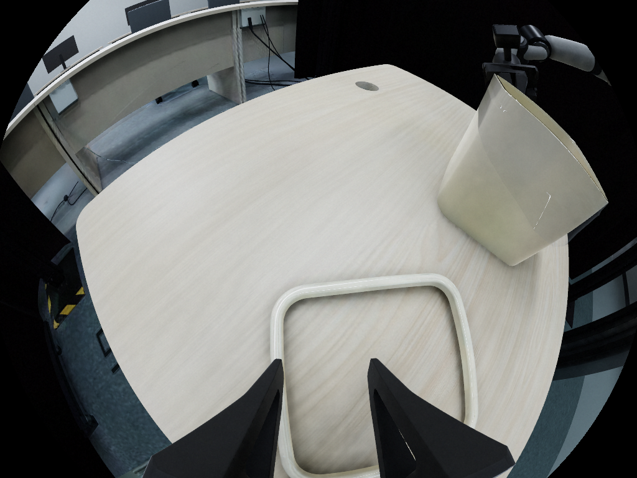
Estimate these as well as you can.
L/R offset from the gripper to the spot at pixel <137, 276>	17.2cm left
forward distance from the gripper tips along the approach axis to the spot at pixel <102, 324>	2.9cm
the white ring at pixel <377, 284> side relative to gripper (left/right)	Right
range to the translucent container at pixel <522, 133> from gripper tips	20.7cm
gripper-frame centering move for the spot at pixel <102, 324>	20.7cm left and 2.8cm down
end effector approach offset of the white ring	7.3cm
